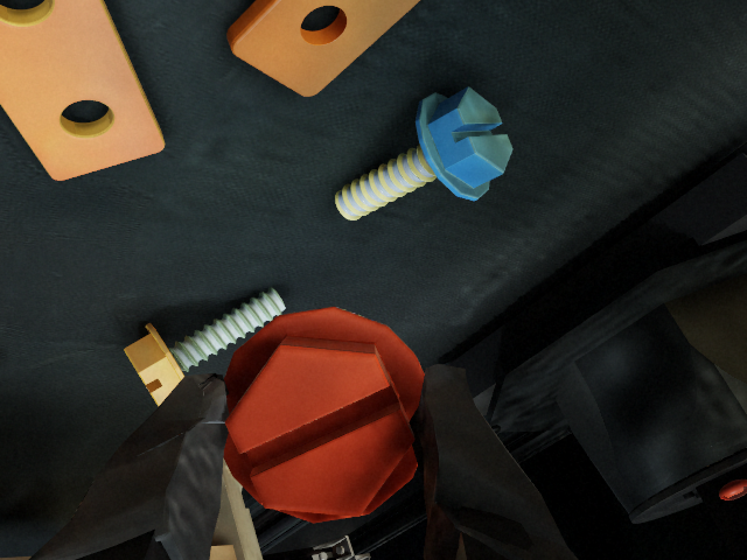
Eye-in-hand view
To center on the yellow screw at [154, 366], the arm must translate left.
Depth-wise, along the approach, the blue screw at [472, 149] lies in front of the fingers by 4.0 inches.
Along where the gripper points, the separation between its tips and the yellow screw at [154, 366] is 3.7 inches.
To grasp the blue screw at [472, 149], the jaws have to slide right.
